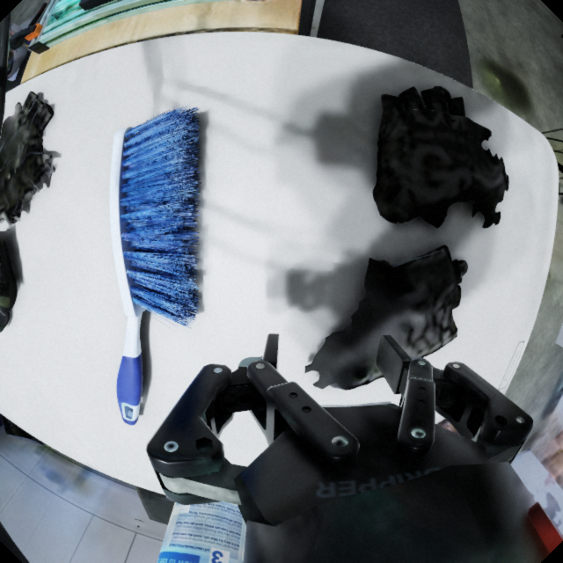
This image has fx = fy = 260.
(1) To center the gripper on the spot at (381, 186), go left or right?
Solution: Right.
(2) Estimate the distance between the fingertips and the spot at (252, 258).
Solution: 0.090 meters.
(3) distance camera the spot at (381, 186)
Solution: 0.190 meters.
(4) sideways + vertical offset from gripper axis to the spot at (96, 409)
Solution: Left by 0.270 meters, down by 0.141 meters.
(5) If the hand keeps moving straight where it points, how far until the fingertips are level with the spot at (96, 409)?
Solution: 0.054 meters.
(6) Up or down, going by the wrist camera, to point the end effector at the spot at (381, 186)?
Solution: Up.
